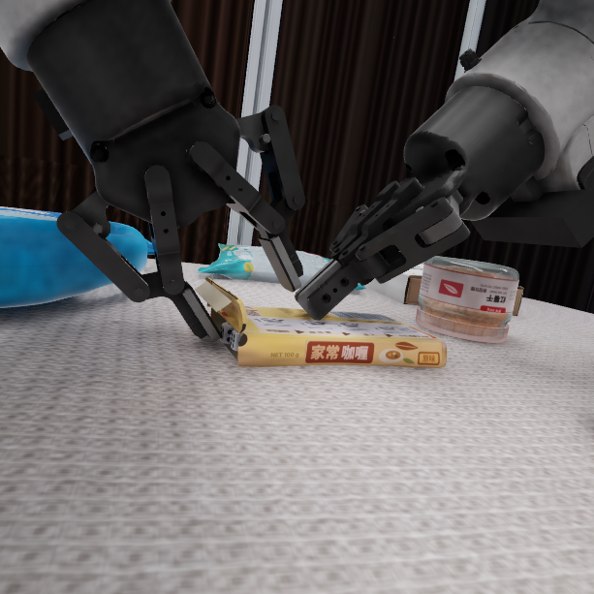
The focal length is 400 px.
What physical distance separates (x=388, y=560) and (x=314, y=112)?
2.867ft

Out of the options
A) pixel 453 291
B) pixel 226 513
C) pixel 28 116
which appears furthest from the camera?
pixel 28 116

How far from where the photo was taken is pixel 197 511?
109 millimetres

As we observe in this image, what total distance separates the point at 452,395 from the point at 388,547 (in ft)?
0.445

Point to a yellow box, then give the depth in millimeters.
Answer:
(377, 340), 258 millimeters

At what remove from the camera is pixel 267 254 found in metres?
0.260

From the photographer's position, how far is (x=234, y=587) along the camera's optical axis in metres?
0.089

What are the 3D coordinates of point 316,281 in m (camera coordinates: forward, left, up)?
(0.266, -0.012, 0.010)

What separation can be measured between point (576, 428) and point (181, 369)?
0.200m

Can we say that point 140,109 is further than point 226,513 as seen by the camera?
Yes

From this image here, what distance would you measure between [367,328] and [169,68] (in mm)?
190

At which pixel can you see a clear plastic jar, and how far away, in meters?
(453, 291), 0.378 meters

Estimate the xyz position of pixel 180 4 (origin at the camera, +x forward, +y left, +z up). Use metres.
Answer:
(0.729, 0.216, 0.540)

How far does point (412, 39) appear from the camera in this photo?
91.7cm

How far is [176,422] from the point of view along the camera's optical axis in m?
0.152

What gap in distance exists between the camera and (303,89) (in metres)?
0.831

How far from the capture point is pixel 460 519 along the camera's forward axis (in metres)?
0.126

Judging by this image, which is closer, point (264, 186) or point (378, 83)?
point (264, 186)

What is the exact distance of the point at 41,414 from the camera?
0.142 metres
